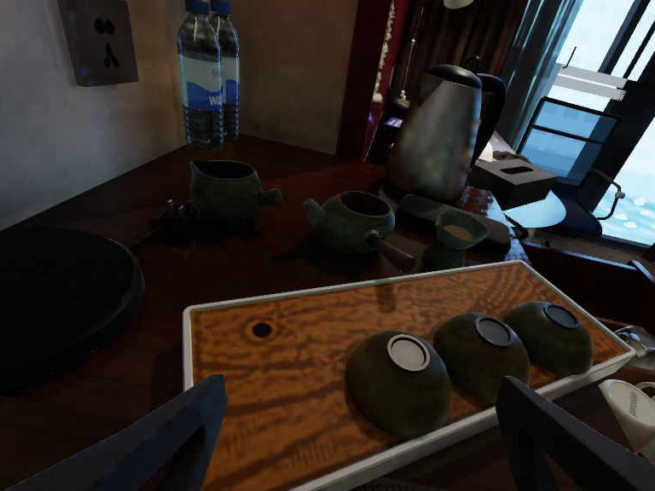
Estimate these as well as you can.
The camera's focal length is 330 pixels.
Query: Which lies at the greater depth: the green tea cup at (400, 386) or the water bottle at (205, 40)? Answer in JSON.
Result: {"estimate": "water bottle"}
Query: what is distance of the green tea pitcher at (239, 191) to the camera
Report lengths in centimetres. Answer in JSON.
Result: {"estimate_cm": 39.7}
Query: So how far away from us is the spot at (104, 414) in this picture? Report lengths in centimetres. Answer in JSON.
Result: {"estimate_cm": 23.0}
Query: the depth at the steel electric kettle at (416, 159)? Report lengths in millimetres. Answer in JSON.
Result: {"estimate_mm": 540}
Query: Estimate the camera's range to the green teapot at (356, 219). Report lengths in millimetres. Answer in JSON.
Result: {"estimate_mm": 379}
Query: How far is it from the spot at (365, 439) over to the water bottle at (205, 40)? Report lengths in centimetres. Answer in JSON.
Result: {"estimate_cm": 57.4}
